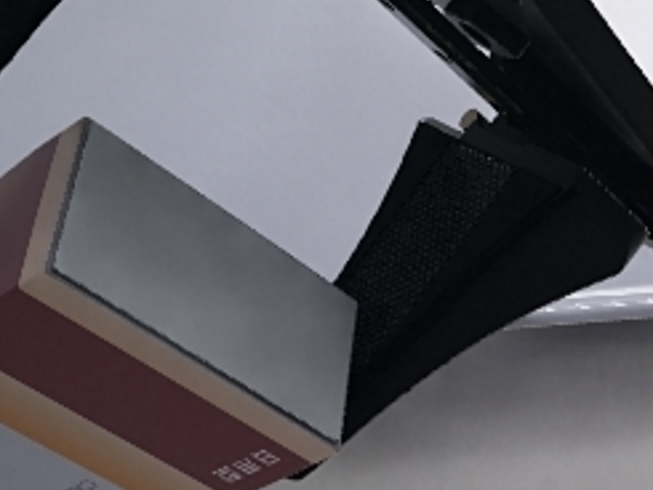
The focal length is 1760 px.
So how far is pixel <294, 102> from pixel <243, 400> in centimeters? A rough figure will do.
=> About 19 cm.
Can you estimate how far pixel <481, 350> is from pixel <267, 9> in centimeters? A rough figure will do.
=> About 12 cm.
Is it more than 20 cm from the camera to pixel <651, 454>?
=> Yep.
